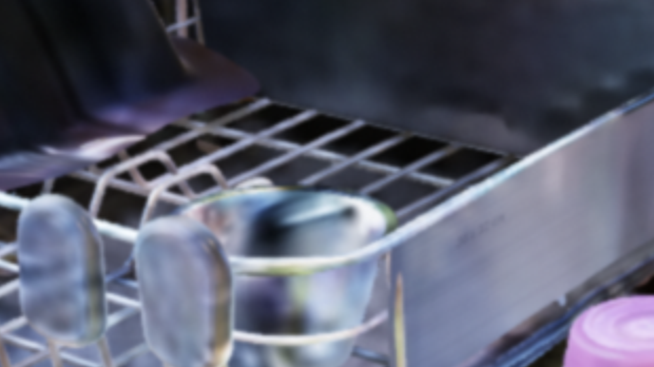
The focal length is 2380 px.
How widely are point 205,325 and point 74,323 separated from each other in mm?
66

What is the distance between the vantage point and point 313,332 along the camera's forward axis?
2.975 feet

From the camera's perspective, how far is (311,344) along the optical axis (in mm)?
910

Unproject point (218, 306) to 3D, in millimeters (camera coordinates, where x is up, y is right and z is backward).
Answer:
(-43, -38, -833)

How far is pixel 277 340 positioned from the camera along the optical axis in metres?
0.878

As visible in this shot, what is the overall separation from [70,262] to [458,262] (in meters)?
0.154

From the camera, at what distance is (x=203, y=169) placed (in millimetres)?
1065

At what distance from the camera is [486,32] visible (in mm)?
1140

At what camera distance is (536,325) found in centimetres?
105.2

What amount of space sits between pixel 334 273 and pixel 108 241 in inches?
11.14

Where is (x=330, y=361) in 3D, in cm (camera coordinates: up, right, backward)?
(-6.9, 0.1, -92.2)

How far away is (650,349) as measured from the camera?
853mm

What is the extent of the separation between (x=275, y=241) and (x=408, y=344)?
8.9 centimetres

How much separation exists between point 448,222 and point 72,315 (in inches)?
5.81

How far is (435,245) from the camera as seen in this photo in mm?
907

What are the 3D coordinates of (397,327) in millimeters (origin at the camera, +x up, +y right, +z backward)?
(-54, 27, -898)

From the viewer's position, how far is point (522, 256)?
3.159 ft
